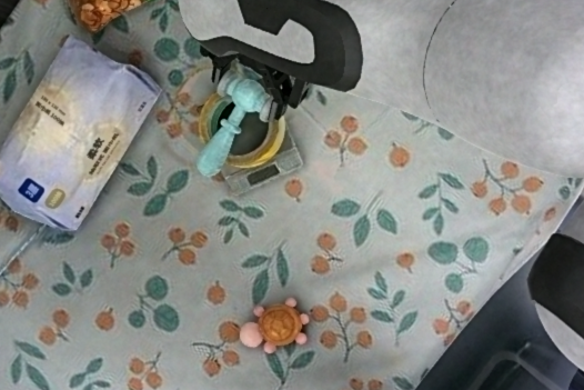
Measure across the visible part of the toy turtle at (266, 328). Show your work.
Real size ~ 8.7 cm
Edges: (239, 336), (308, 317)
Size in the image = sqrt((308 - 239)**2 + (336 - 317)**2) = 72 px
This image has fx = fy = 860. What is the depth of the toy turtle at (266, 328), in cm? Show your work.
Depth = focal length * real size / size in the image = 860 * 8.7 / 72 = 103.9 cm
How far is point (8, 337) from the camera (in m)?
1.15
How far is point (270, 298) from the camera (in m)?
1.07
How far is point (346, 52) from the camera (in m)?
0.57
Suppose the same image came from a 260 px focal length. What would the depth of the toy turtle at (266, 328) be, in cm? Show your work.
Depth = focal length * real size / size in the image = 260 * 8.7 / 72 = 31.4 cm
